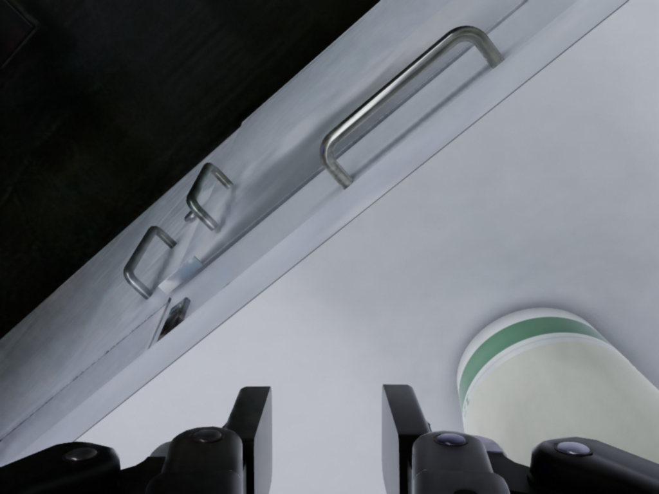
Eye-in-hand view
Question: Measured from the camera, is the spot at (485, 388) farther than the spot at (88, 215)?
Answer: no

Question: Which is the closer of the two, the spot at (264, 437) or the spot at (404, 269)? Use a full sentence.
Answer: Depth-wise, of the spot at (264, 437) and the spot at (404, 269), the nearer is the spot at (264, 437).

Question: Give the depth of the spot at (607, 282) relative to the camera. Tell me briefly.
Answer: The depth at the spot at (607, 282) is 25.2 cm.

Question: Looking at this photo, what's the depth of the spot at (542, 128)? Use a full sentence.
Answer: The camera sees the spot at (542, 128) at a depth of 22.7 cm.

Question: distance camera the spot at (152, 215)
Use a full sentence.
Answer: From the lens, the spot at (152, 215) is about 91.9 cm away.

